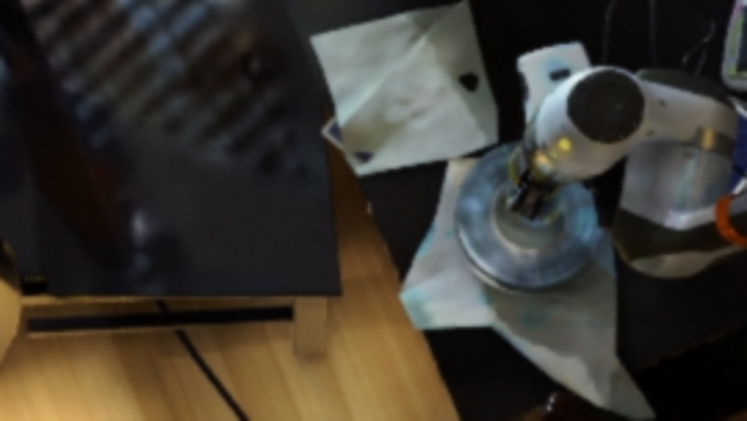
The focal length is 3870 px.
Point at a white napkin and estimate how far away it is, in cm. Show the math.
Pixel: (408, 103)
Edges: (335, 110), (484, 69)
Size in the image = √((484 − 335)² + (110 − 69)²) = 155 px
Physical size ≈ 16.3 cm
Depth = focal length × physical size ÷ size in the image = 3870 × 16.3 ÷ 155 = 407.0 cm
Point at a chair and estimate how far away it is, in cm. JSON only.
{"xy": [178, 184], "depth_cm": 434.7}
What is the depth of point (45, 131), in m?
4.361
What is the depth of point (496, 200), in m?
4.012
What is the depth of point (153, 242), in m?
4.330
